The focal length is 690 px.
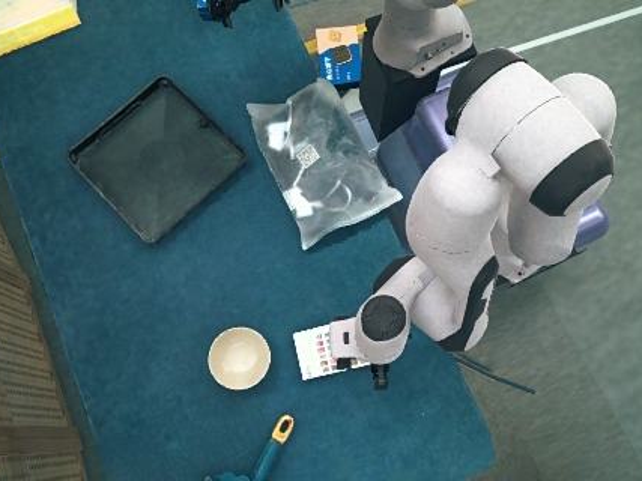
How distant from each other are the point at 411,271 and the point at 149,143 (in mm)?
716

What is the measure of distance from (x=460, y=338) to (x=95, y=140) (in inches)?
36.12

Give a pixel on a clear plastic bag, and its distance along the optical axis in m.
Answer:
[319,160], 1.410 m

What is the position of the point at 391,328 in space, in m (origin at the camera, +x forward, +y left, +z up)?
(1.022, -0.106, -0.131)

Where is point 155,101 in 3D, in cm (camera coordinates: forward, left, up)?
(153.0, 36.5, 30.7)

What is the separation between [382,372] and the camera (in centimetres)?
123.6

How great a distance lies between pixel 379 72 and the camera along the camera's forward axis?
1569mm

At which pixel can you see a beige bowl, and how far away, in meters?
(244,350), 1.377 meters

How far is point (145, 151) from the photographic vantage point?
1.50 m

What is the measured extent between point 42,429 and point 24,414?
78 mm

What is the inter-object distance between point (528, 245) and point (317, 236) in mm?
488

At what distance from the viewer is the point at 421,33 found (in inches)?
55.92

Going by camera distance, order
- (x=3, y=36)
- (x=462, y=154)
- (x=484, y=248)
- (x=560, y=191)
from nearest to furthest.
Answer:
1. (x=560, y=191)
2. (x=462, y=154)
3. (x=484, y=248)
4. (x=3, y=36)

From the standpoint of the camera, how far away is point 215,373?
133.0 cm

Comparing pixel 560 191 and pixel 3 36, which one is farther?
pixel 3 36

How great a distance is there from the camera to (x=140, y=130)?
4.963 feet

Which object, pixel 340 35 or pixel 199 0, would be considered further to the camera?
pixel 340 35

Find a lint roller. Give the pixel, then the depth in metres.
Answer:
(268, 451), 1.303 metres

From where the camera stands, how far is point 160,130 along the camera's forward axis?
1512 millimetres

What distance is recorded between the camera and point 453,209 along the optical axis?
788 millimetres

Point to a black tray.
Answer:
(139, 176)
